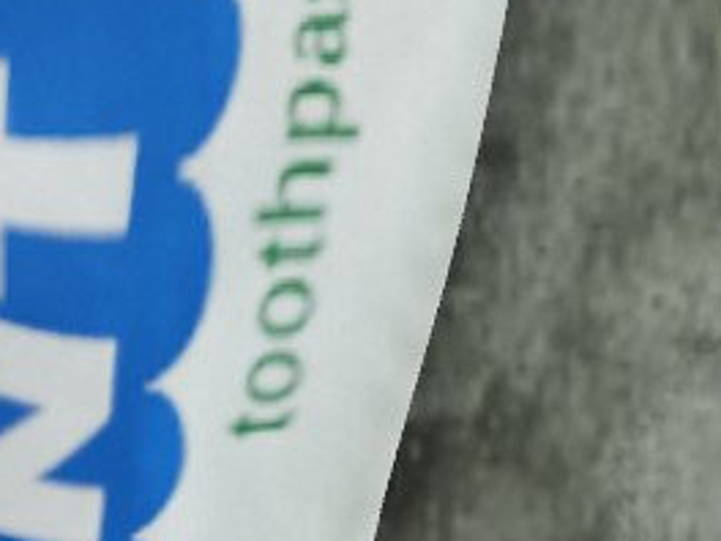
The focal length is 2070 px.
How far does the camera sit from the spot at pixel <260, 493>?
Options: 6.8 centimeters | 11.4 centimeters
11.4 centimeters
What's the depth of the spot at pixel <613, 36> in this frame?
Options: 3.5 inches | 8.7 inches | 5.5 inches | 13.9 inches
5.5 inches
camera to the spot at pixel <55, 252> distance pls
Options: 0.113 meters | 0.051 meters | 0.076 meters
0.113 meters
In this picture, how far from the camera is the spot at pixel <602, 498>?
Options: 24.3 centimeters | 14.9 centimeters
14.9 centimeters
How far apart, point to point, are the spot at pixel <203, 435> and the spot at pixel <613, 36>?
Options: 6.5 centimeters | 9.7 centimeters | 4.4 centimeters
4.4 centimeters
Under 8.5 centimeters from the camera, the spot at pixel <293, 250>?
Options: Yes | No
No
